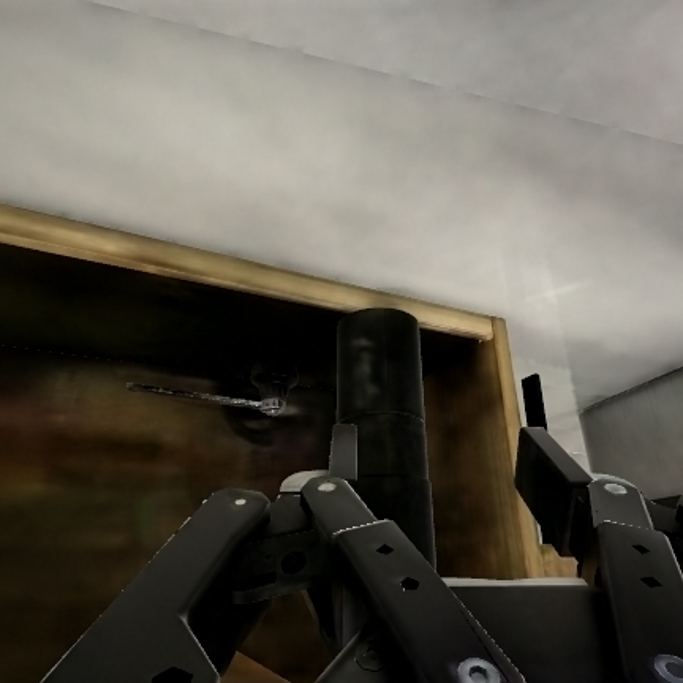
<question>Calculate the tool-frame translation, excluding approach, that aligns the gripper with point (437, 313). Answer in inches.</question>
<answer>right 0.6 in and up 1.2 in</answer>
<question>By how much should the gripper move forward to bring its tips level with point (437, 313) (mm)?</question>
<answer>about 79 mm</answer>
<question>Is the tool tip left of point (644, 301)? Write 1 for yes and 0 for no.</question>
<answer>1</answer>
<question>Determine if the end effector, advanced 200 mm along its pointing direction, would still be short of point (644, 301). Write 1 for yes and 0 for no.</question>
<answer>0</answer>
